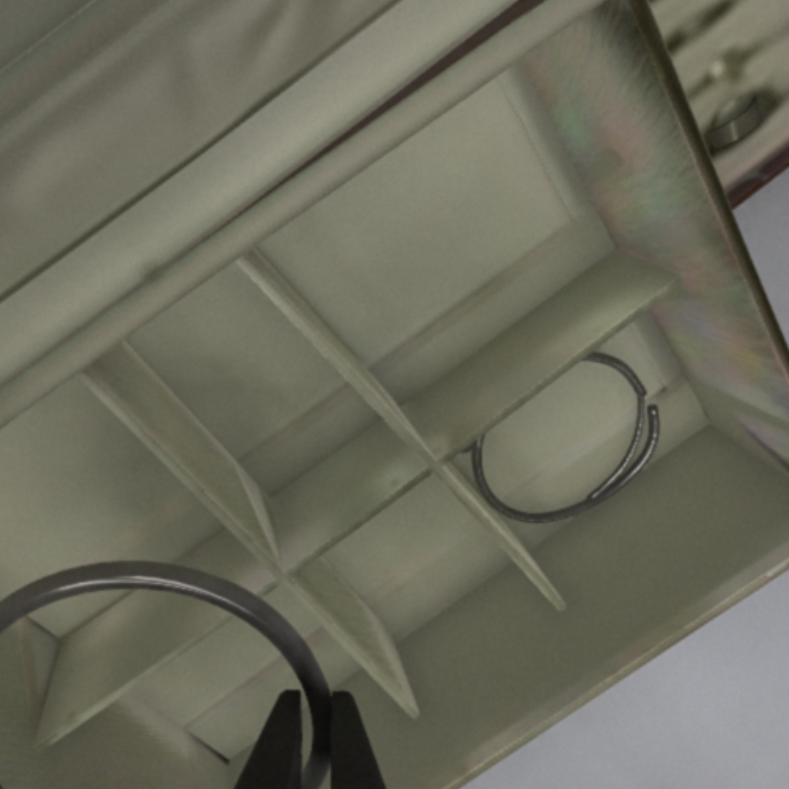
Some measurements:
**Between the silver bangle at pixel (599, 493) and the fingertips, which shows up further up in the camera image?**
In the camera image, the silver bangle at pixel (599, 493) appears further up.

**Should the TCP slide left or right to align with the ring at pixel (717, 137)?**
The lateral correction needed for the ring at pixel (717, 137) is to the right.

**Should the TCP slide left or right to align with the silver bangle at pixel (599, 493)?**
The lateral correction needed for the silver bangle at pixel (599, 493) is to the right.

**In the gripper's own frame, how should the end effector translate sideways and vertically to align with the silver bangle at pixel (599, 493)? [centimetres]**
The alignment correction needed for the silver bangle at pixel (599, 493) in the tool frame is 10.1 centimetres right and 3.9 centimetres down.

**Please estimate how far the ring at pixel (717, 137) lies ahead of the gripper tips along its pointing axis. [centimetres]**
The approach-axis offset between the TCP and the ring at pixel (717, 137) is 11.1 centimetres.

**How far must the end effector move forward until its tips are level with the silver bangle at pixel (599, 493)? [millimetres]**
The forward distance from the fingertips along the gripper's pointing direction to the silver bangle at pixel (599, 493) is 126 millimetres.

